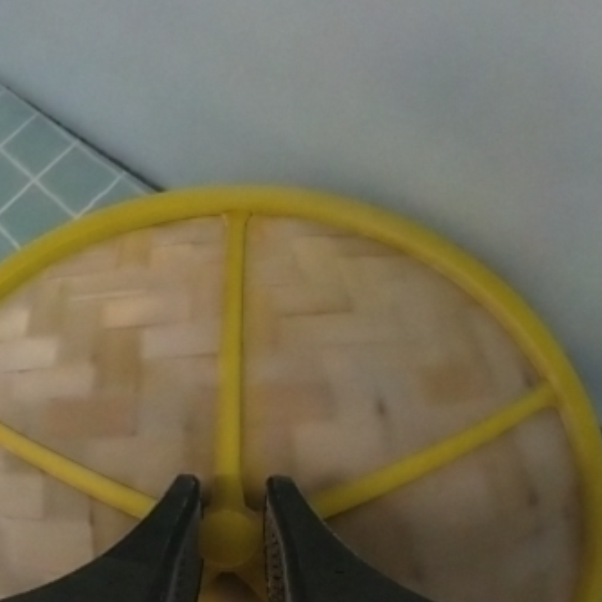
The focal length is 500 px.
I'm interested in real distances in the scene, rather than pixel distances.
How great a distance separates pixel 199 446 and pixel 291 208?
0.10 meters

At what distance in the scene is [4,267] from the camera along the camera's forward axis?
168mm

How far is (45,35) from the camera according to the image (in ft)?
0.77

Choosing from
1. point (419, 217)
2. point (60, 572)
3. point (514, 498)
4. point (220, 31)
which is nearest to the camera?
point (60, 572)

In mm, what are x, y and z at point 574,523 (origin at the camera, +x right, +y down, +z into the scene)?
(92, 82, 148)

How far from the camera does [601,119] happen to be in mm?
121

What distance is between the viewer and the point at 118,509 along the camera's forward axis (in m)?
0.12

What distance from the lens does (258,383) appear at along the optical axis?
14.6 centimetres

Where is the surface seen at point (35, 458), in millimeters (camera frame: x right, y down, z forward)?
(-73, 50, 129)

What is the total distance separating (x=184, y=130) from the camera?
0.782ft

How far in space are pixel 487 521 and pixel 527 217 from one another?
103mm

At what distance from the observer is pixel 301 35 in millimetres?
151

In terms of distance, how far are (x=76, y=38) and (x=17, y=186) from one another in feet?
0.38

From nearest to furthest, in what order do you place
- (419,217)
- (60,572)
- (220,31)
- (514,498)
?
(60,572) → (514,498) → (220,31) → (419,217)

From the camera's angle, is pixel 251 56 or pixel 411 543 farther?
pixel 251 56

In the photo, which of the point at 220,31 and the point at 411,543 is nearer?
the point at 411,543

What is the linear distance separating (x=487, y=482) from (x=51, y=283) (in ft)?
0.52

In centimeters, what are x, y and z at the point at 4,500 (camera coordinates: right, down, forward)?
(-8.3, 6.5, 12.6)

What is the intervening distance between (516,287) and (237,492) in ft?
0.47

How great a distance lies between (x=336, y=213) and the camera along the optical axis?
18.9 cm

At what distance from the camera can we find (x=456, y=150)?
160 millimetres

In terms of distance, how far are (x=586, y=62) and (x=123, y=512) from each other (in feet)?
0.56

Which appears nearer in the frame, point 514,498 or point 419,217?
point 514,498
